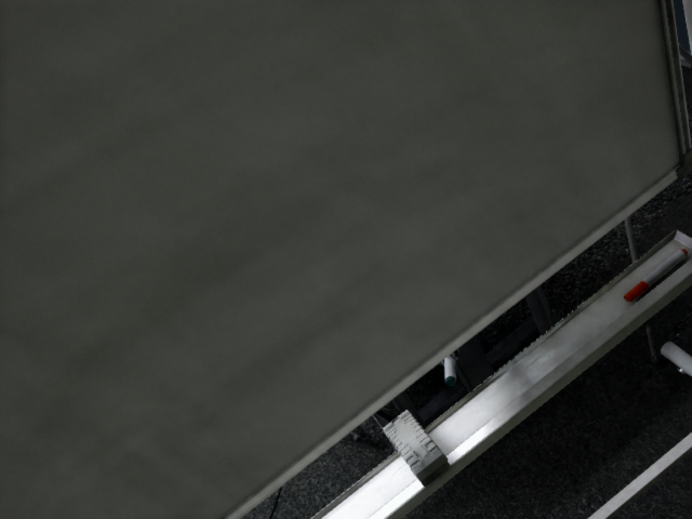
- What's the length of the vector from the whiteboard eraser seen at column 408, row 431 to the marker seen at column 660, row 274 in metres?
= 0.51
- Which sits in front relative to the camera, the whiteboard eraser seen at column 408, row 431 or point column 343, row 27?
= point column 343, row 27
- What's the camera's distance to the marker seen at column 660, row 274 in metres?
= 1.28
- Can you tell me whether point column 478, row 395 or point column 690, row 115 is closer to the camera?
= point column 478, row 395
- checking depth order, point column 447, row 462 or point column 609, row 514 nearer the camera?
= point column 447, row 462
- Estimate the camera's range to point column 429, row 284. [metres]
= 1.01
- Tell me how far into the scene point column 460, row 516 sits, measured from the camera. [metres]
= 1.87
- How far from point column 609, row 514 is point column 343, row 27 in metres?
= 1.19
